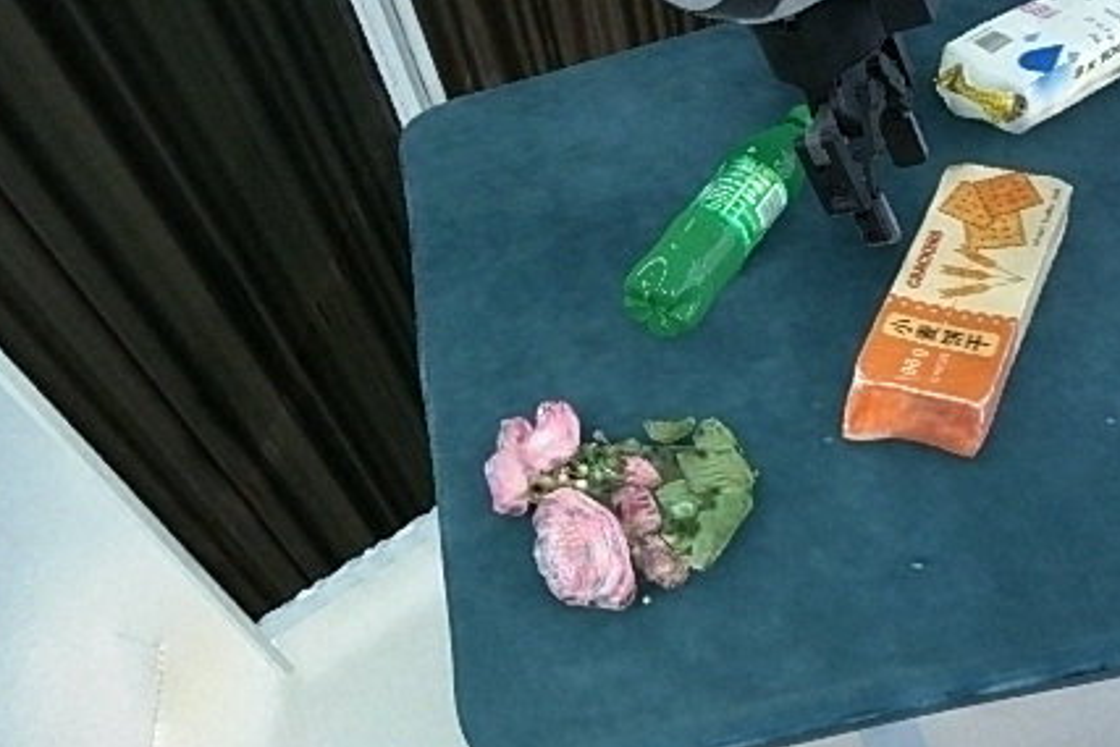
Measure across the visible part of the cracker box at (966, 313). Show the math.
Physical size ≈ 9.0 cm
Edge pixels: (892, 285), (1022, 335)
Size in the image = √((1022 − 892)² + (335 − 285)²) = 139 px
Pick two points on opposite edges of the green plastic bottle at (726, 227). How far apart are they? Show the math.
Physical size ≈ 5.6 cm
Edge pixels: (695, 201), (751, 248)
Size in the image = √((751 − 695)² + (248 − 201)²) = 73 px
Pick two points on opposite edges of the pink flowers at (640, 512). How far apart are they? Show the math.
Physical size ≈ 16.5 cm
Edge pixels: (493, 495), (739, 524)
Size in the image = √((739 − 493)² + (524 − 495)²) = 248 px
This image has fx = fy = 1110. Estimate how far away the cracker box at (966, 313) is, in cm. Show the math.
Distance from the camera = focal length × physical size / size in the image = 1110 × 9.0 / 139 = 71.9 cm
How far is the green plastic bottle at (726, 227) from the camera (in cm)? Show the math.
Distance from the camera = focal length × physical size / size in the image = 1110 × 5.6 / 73 = 85.2 cm
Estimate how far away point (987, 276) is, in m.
0.748
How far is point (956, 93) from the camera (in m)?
0.891
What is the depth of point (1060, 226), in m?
0.792
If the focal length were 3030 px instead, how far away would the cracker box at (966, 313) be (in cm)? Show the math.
Distance from the camera = focal length × physical size / size in the image = 3030 × 9.0 / 139 = 196.2 cm
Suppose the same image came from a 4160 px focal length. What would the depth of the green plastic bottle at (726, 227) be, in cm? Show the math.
Distance from the camera = focal length × physical size / size in the image = 4160 × 5.6 / 73 = 319.1 cm
